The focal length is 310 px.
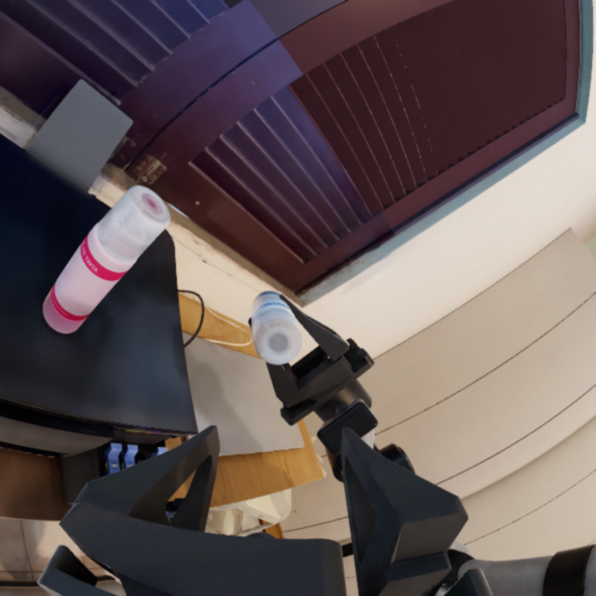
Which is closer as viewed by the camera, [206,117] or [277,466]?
[206,117]

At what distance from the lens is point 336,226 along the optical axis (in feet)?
2.430

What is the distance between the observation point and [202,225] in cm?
59.3

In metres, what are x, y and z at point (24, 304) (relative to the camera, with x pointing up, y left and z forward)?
(-0.005, 0.208, 0.167)

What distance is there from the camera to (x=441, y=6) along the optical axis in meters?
0.326

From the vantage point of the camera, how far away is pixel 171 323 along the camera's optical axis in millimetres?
320

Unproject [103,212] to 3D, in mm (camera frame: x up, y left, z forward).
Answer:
(101, 230, 302)

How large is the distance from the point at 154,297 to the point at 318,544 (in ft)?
1.037

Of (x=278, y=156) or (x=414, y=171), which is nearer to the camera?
(x=278, y=156)

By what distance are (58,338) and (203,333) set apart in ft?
1.571

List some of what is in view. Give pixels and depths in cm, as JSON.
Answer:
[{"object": "window shutter", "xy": [262, 184], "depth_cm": 57.0}, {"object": "pink ink bottle", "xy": [100, 267], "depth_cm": 15.9}, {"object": "blue ink bottle", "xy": [268, 296], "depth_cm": 28.5}, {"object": "translucent bottle cap", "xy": [141, 207], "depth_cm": 14.8}]

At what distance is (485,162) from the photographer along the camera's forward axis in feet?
2.241

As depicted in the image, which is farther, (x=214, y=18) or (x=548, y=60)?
(x=548, y=60)

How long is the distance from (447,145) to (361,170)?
24.6cm

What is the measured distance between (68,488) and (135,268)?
0.881ft

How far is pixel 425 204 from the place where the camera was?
2.484 ft

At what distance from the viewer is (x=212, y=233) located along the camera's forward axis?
61.9 centimetres

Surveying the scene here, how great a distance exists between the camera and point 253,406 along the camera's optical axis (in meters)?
0.630
